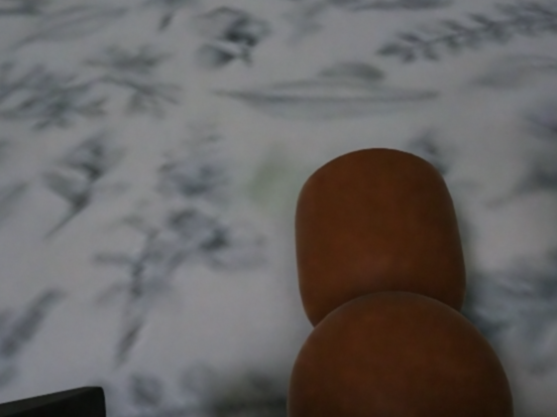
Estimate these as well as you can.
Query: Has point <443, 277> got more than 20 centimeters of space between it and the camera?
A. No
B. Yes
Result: A.
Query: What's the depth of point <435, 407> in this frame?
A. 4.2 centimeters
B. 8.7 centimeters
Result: B.
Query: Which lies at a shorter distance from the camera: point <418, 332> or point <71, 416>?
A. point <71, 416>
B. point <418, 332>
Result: A.
